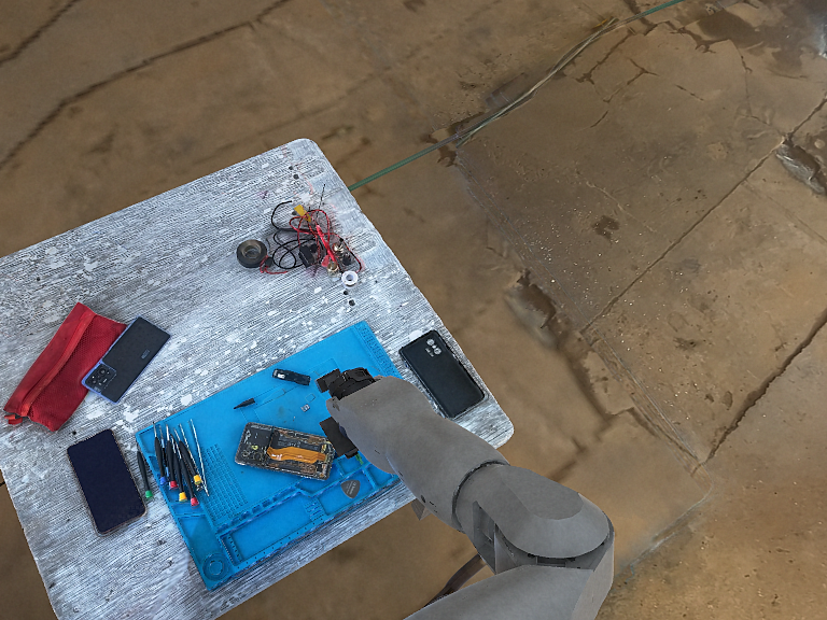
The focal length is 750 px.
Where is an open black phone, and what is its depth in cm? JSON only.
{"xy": [302, 455], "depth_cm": 131.5}
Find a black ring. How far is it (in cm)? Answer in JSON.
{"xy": [242, 259], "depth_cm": 149.1}
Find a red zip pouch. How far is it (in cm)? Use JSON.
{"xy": [80, 341], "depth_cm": 138.3}
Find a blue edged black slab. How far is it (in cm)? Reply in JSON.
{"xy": [107, 380], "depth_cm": 135.9}
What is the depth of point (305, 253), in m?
1.504
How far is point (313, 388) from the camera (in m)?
1.390
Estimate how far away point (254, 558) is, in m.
1.227
